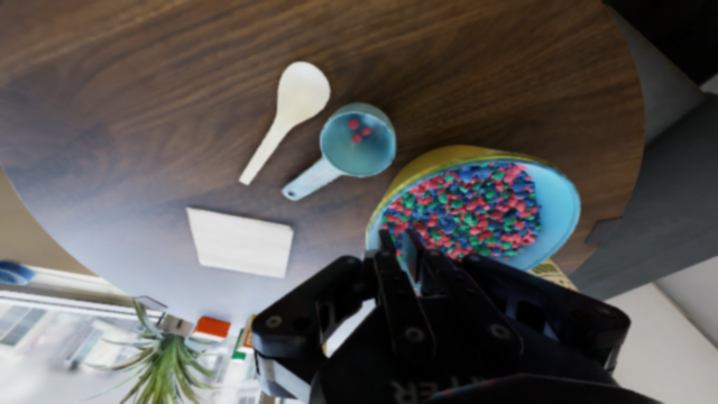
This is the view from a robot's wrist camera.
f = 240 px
| depth at the bowl seen at column 565, row 210 | 19 cm |
| depth at the white napkin seen at column 263, row 253 | 33 cm |
| depth at the blue measuring spoon seen at column 383, row 152 | 21 cm |
| depth at pixel column 272, row 357 | 8 cm |
| depth at pixel column 138, row 130 | 21 cm |
| depth at the green plant seen at column 167, row 342 | 75 cm |
